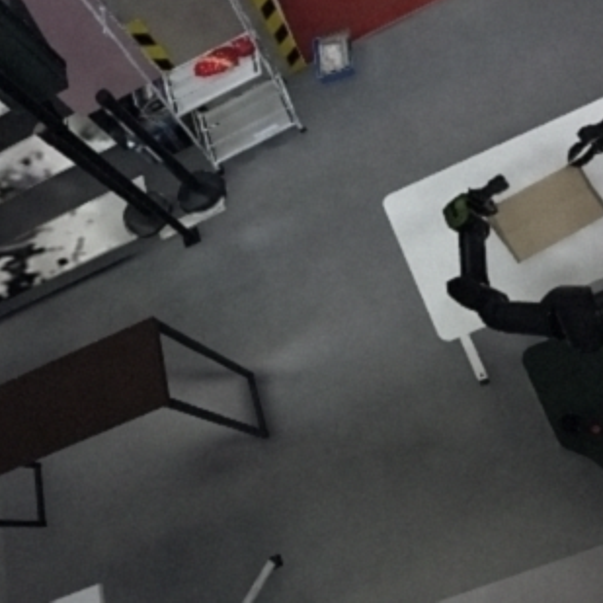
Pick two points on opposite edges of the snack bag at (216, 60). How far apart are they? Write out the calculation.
Real size ≈ 23.8 cm
Edges: (193, 68), (236, 54)
Apparent size = √((236 − 193)² + (68 − 54)²) = 45 px
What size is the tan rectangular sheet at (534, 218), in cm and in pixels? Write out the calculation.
Real size ≈ 34.5 cm
Edges: (499, 238), (592, 186)
Apparent size = √((592 − 499)² + (238 − 186)²) = 107 px
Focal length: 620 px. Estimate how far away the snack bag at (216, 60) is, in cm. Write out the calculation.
Distance = focal length × real size ÷ apparent size = 620 × 23.8 ÷ 45 = 327.9 cm
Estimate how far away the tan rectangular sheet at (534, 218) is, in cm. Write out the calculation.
Distance = focal length × real size ÷ apparent size = 620 × 34.5 ÷ 107 = 199.9 cm
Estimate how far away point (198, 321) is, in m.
3.277
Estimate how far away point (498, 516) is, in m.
2.526
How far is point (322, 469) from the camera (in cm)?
280.7
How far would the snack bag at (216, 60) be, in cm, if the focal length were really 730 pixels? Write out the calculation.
Distance = focal length × real size ÷ apparent size = 730 × 23.8 ÷ 45 = 386.1 cm
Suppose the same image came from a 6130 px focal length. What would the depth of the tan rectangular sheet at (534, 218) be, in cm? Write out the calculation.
Distance = focal length × real size ÷ apparent size = 6130 × 34.5 ÷ 107 = 1976.5 cm
